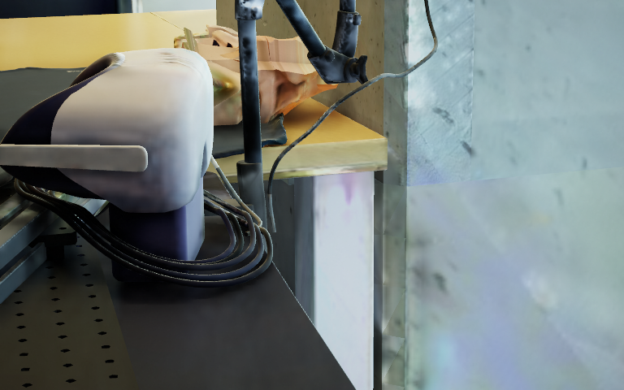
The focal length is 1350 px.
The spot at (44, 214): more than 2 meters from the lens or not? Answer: No.
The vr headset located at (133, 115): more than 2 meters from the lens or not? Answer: No.
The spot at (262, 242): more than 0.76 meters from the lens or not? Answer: Yes.
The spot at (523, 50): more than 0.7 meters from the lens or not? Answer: Yes.
